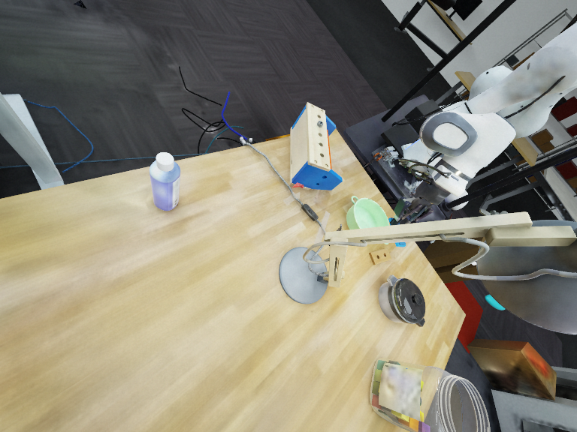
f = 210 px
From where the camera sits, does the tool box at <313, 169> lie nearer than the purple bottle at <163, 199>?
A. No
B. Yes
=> A. No
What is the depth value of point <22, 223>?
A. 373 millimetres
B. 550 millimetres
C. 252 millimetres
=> A. 373 millimetres
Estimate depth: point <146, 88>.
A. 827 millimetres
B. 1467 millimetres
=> B. 1467 millimetres
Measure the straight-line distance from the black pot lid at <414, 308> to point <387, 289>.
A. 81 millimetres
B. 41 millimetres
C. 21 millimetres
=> A. 81 millimetres
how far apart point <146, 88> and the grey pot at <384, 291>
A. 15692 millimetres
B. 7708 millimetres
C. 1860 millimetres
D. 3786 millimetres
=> C. 1860 millimetres
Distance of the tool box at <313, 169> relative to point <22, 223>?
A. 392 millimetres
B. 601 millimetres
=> B. 601 millimetres
